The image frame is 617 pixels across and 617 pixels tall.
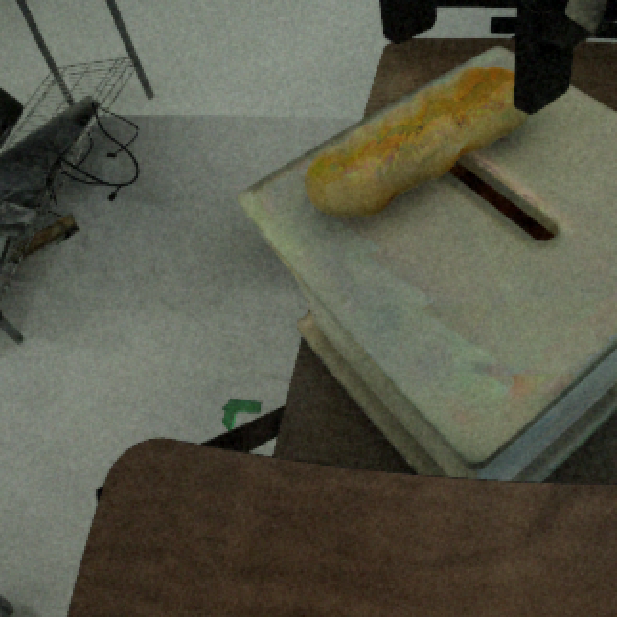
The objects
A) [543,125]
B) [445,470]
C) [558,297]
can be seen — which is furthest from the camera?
[445,470]

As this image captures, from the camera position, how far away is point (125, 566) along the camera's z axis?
0.515 ft

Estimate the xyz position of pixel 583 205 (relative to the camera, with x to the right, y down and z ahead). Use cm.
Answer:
(10.1, -3.7, 20.7)

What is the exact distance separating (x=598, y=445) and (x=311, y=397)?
0.478ft

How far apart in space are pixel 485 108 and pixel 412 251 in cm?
6.5

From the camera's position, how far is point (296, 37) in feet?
6.06

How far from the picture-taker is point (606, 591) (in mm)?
123

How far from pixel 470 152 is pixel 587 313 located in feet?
0.28

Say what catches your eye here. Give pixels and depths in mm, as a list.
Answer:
- yellow bread loaf (366, 171): 215 mm

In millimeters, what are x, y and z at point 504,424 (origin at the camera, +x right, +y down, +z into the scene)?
(57, 35, 172)

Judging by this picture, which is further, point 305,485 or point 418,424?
point 418,424

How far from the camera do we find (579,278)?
0.626 feet

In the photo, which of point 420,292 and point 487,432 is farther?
point 420,292

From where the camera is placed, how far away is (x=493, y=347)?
18.6 cm

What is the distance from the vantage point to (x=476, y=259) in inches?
8.10

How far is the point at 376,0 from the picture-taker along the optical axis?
1.89m

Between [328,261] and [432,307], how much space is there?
43 mm

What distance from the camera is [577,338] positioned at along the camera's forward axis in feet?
0.59
